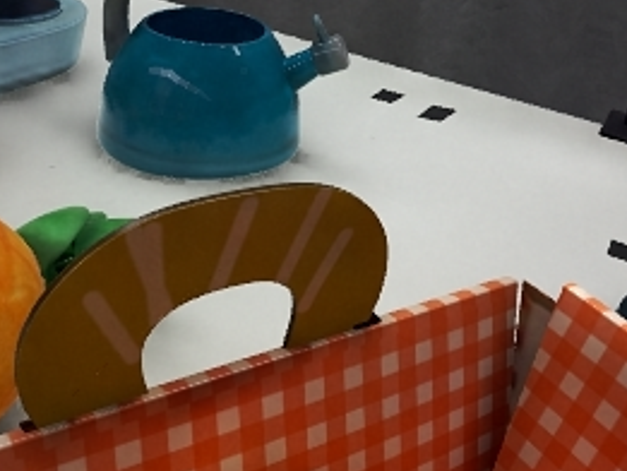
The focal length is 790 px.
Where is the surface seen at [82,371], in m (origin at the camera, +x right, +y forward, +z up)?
(-0.041, 0.141, -0.024)

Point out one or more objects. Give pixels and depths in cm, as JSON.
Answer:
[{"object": "teal kettle", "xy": [215, 90], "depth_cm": 42.4}]

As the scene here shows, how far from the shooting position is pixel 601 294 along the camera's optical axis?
1.270 feet

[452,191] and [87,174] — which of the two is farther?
[452,191]

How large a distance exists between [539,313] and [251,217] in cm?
9.3

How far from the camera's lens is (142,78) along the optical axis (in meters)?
0.427

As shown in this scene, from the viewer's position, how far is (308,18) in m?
1.112

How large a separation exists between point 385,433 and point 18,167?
31.5 centimetres

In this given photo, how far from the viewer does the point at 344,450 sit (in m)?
0.181

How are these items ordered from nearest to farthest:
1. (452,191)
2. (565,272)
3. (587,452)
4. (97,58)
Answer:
(587,452) < (565,272) < (452,191) < (97,58)

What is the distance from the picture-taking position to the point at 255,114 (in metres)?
0.437

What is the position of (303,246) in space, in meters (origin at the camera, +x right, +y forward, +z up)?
(-0.002, 0.158, -0.002)

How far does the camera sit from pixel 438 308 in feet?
0.627

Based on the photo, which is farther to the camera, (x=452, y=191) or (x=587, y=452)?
(x=452, y=191)

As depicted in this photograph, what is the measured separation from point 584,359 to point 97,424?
0.113 meters

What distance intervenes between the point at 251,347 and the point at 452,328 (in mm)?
143

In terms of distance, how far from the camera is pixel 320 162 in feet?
1.574

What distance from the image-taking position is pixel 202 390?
0.519 feet
